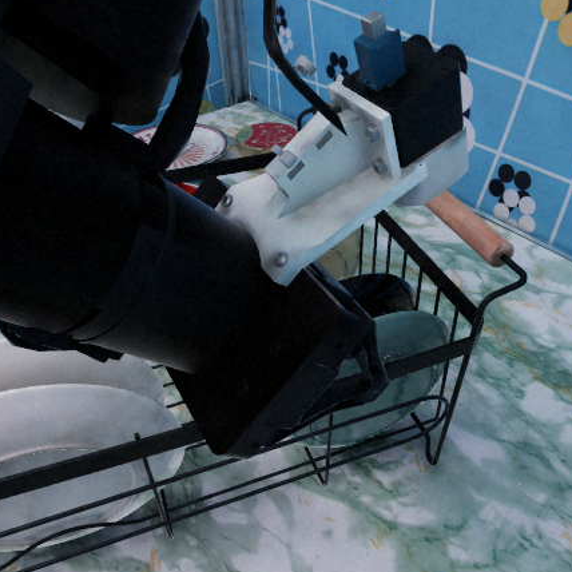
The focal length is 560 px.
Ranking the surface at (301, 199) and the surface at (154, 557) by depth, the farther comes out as the surface at (154, 557).
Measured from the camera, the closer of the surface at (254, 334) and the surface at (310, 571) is the surface at (254, 334).
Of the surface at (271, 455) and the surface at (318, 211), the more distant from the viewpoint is the surface at (271, 455).
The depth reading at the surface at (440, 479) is 0.45 m.
